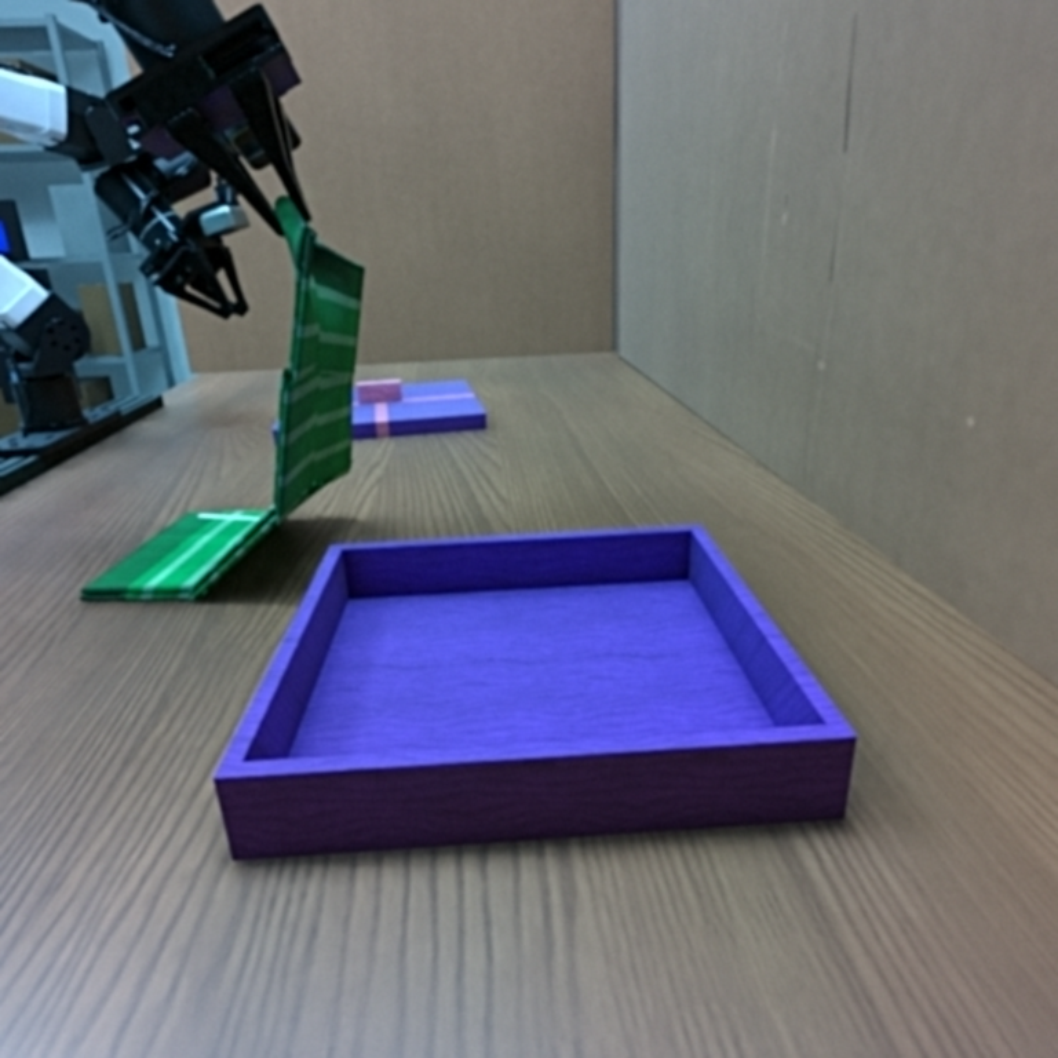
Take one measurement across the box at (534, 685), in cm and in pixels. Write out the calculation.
Actual span ≈ 23.5 cm
Opposite edges: (249, 705), (805, 667)
Span in the image = √((805 − 249)² + (705 − 667)²) = 557 px
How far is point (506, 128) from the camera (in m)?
1.289
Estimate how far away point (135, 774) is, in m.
0.329
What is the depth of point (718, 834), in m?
0.284
